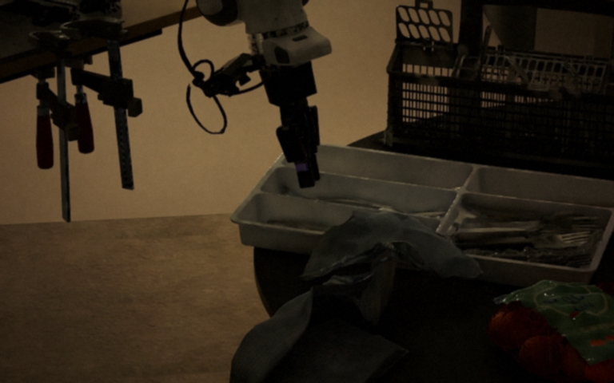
**Question:** i need the depth for the crumpled cloth near <417, 245>
**Answer:** Roughly 2.48 metres

**Question:** i need the depth for the fork near <561, 224>
**Answer:** Roughly 2.60 metres

**Question:** i need the depth for the dishwasher cutlery basket near <445, 53>
**Answer:** Roughly 2.90 metres

**Question:** i need the depth for the knife near <514, 233>
**Answer:** Roughly 2.57 metres

**Question:** i need the depth for point <443, 321>
**Answer:** Roughly 2.42 metres

**Question:** i need the depth for point <112, 369>
**Answer:** Roughly 3.74 metres

**Question:** Please report the distance between the lens and point <460, 377>.
**Answer:** Roughly 2.30 metres

